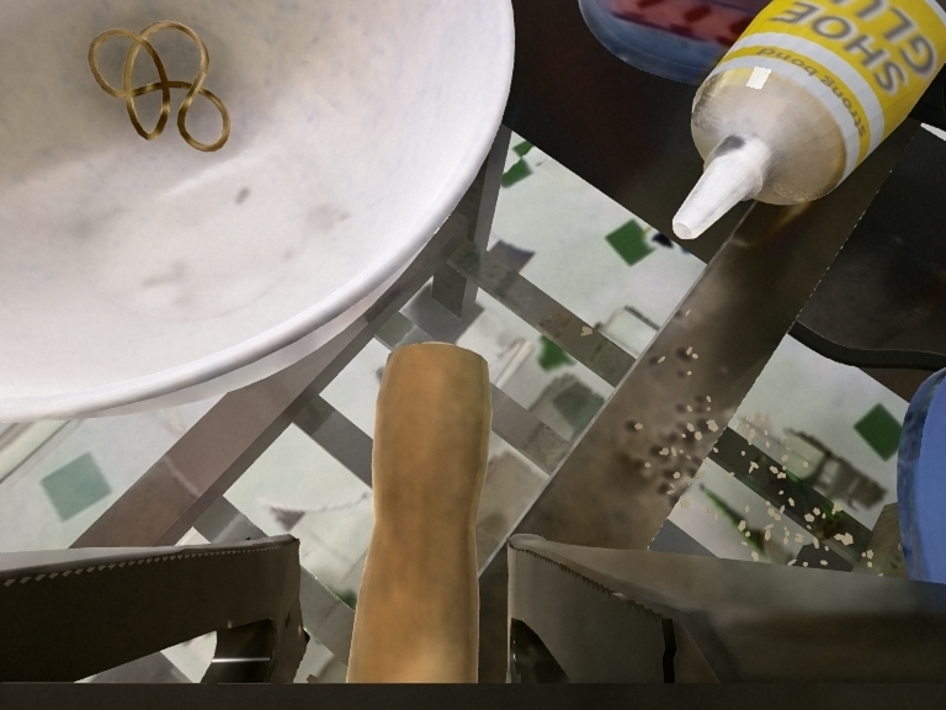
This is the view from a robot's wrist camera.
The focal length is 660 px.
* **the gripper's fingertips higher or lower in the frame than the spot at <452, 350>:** lower
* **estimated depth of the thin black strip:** 15 centimeters
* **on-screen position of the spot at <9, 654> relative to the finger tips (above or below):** below
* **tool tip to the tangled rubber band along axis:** 5 centimeters
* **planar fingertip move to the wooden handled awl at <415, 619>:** 0 centimeters right, then 1 centimeter down
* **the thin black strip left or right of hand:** right
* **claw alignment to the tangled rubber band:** 7 centimeters left, then 9 centimeters up
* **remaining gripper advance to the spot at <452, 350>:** 3 centimeters
